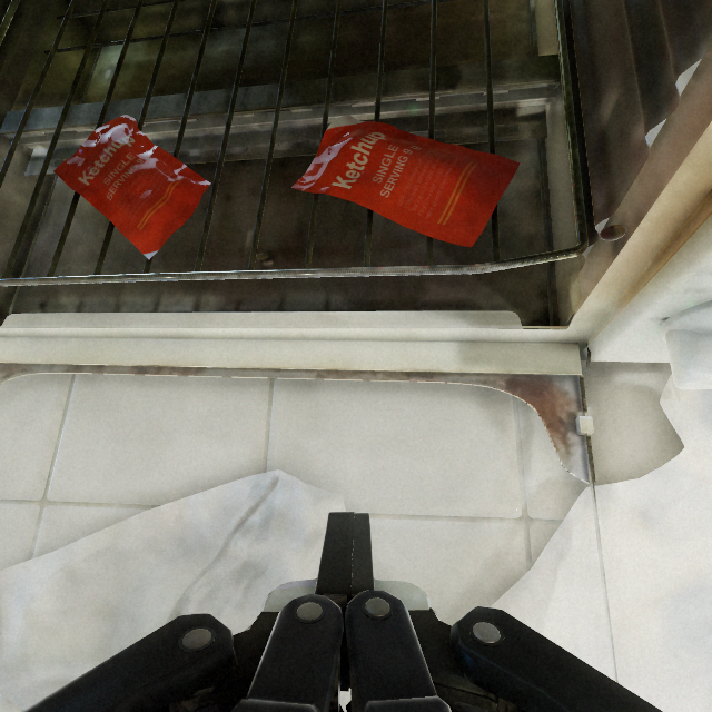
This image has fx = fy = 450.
The in-plane displacement between the gripper axis and point (x=423, y=239) amounts to three centimetres to the right and nine centimetres up.
Point (x=708, y=599) is positioned to the gripper's right.
The gap between the jaw tips and point (x=496, y=70) is about nineteen centimetres.
For the jaws to point directly at point (x=708, y=599), the camera frame direction is down.
The remaining forward travel before the fingers are even with point (x=708, y=599) is two centimetres.
